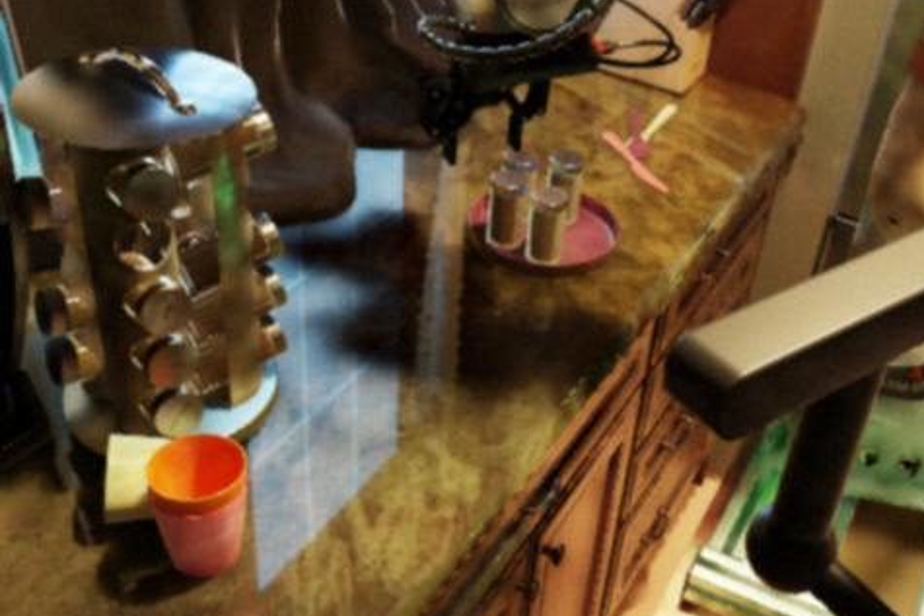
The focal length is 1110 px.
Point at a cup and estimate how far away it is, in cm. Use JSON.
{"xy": [213, 477], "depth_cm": 94.8}
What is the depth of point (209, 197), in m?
1.00
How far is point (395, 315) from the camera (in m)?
1.25
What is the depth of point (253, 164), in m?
1.40
